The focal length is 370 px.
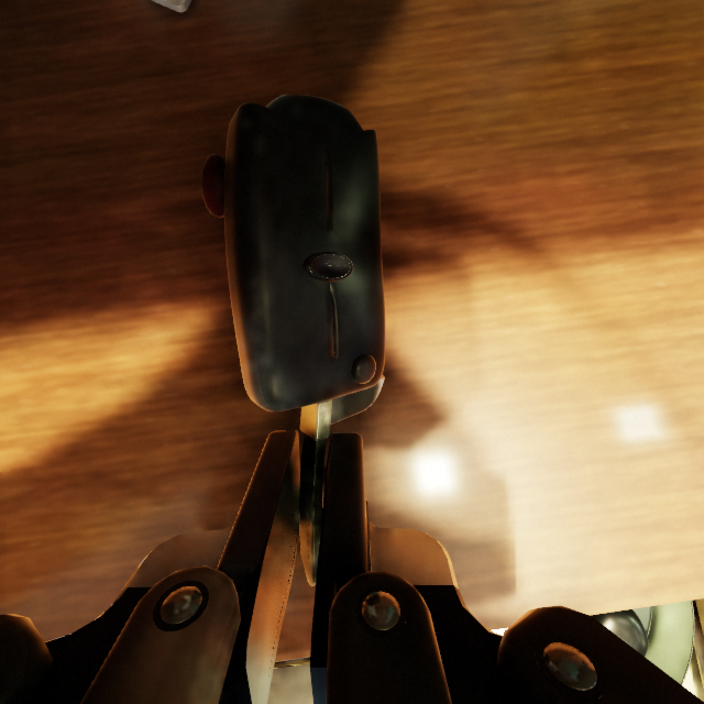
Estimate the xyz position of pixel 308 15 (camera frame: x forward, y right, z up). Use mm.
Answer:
(105, -12, 96)

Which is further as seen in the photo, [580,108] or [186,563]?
[580,108]

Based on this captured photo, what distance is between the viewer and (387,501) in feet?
0.302

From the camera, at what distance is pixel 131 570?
0.298 feet

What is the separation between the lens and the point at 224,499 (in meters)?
0.092

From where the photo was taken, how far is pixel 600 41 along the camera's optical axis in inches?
4.08

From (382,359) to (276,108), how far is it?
5.1 cm

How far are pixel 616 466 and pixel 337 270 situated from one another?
0.086 metres

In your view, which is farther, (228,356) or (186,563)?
(228,356)

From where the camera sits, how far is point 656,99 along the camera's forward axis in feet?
0.334

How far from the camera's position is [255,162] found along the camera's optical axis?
0.204ft

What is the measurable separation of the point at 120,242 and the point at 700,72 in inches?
6.59

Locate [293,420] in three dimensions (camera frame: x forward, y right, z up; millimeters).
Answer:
(94, -15, -18)

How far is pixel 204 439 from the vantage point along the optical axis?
9.4 centimetres

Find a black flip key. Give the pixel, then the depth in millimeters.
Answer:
[318, 326], 70 millimeters

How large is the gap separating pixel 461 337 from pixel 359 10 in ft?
0.322

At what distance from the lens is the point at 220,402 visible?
0.095 metres
